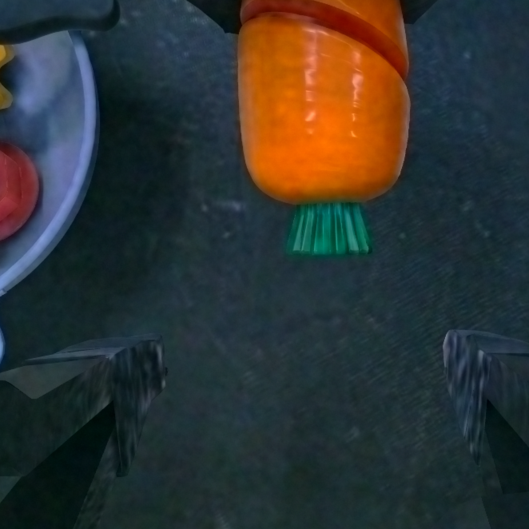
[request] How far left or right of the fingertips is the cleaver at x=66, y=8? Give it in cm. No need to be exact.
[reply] Roughly 6 centimetres to the left.
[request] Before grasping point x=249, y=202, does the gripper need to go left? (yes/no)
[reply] Yes.
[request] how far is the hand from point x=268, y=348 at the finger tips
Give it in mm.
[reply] The fingertips are 102 millimetres from point x=268, y=348.
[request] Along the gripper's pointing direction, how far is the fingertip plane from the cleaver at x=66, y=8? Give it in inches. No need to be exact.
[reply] 2 inches.
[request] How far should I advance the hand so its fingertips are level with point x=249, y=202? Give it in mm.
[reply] 107 millimetres from the fingertips.
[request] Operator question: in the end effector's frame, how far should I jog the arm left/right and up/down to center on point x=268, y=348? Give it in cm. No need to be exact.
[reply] Shift 2 centimetres to the left and 4 centimetres down.
